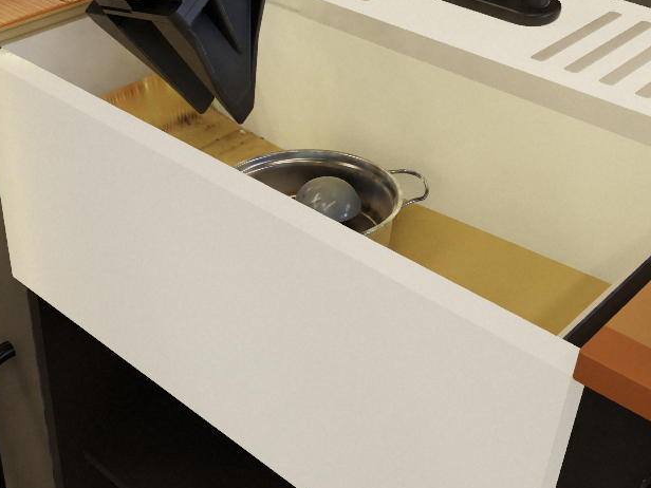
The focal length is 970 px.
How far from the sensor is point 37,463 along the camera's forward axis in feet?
2.300

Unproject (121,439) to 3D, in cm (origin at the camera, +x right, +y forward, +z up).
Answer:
(-14.7, 69.4, -14.1)

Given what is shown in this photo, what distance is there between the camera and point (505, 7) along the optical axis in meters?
0.511

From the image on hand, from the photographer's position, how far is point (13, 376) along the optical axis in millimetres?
664

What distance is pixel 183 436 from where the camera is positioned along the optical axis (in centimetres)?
70.1

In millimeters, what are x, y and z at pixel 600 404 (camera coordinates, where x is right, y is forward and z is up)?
(90, 330, -53)

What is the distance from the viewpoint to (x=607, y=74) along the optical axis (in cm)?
46.7

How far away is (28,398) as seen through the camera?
0.662 meters

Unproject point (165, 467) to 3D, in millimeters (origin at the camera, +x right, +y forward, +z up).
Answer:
(-112, 677, -156)

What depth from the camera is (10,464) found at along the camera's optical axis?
742 mm

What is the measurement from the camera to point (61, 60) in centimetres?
52.2

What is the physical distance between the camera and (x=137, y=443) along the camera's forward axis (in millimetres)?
693
